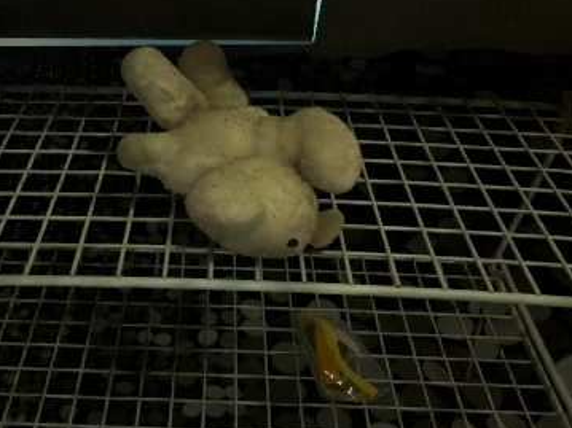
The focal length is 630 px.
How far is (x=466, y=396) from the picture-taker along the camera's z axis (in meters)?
0.77

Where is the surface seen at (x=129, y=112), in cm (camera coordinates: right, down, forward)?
(-29.3, -19.2, 115.9)

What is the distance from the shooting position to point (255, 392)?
27.76 inches

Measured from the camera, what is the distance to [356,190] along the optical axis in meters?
1.05

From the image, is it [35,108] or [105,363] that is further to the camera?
[35,108]

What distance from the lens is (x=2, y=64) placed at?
1261 mm

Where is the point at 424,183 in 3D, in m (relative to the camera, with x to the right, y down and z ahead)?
(0.097, -0.021, 0.466)

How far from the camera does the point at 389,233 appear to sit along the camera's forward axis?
99.1 cm

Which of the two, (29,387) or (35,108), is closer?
(29,387)

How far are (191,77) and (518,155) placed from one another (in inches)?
32.60

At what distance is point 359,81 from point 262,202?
1.07 meters

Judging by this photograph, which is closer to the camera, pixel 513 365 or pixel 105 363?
pixel 105 363

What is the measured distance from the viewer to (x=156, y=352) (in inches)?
28.79

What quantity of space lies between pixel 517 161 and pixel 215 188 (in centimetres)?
87.2

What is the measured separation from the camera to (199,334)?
2.461 feet

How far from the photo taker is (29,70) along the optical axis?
125.5 cm

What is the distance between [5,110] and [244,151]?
911mm
